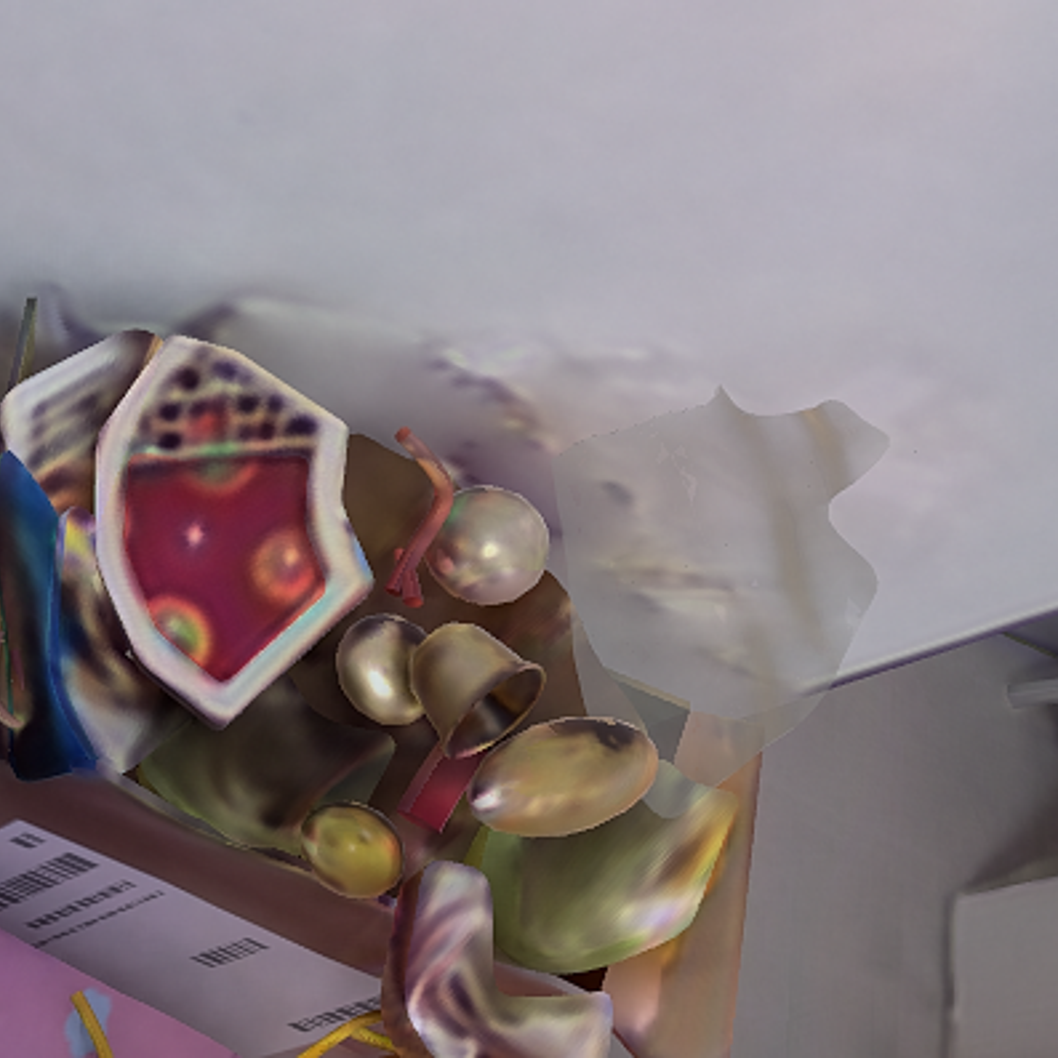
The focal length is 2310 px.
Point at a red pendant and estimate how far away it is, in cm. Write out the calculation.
Location: (251, 481)
Opposite edges: (125, 640), (317, 405)
Size in pixels = √((317 - 125)² + (640 - 405)²) = 303 px
Physical size ≈ 7.1 cm
Depth = focal length · physical size / size in pixels = 2310 · 7.1 / 303 = 54.1 cm
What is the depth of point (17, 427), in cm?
53.7
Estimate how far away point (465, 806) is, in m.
0.58
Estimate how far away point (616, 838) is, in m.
0.59
